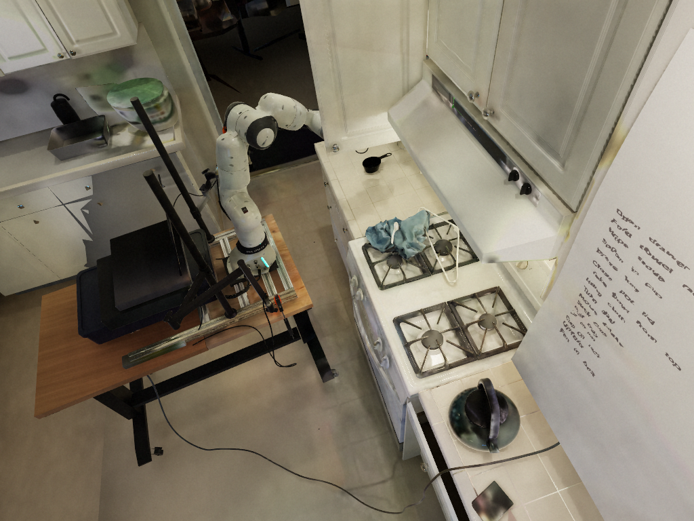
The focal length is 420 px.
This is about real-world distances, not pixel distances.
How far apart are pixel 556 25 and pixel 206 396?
2.456 metres

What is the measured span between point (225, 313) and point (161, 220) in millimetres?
1525

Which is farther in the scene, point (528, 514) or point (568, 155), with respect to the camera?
point (528, 514)

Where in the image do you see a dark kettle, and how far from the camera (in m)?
(492, 445), 1.209 m

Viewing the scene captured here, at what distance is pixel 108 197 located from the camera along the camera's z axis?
2.690 metres

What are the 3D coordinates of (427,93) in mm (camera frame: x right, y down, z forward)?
(260, -539, 1353)

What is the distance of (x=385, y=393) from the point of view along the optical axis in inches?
76.68

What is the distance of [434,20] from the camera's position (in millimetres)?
1219

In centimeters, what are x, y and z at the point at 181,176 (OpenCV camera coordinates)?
(-107.7, -54.9, 271.7)

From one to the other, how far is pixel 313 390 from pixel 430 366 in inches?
43.54

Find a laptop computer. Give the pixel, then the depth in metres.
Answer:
(155,247), 1.719 metres

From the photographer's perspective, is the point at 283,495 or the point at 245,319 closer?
the point at 245,319

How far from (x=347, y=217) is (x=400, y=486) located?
136.1 centimetres

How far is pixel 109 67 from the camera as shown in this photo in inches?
104.83

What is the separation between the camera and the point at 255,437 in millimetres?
2313

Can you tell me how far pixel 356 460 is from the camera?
218.3 cm

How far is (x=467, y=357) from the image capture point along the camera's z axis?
150.9 cm

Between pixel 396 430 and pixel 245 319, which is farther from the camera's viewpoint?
pixel 396 430

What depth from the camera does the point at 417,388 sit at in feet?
4.764

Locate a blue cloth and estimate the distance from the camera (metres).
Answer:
(410, 247), 1.748 metres
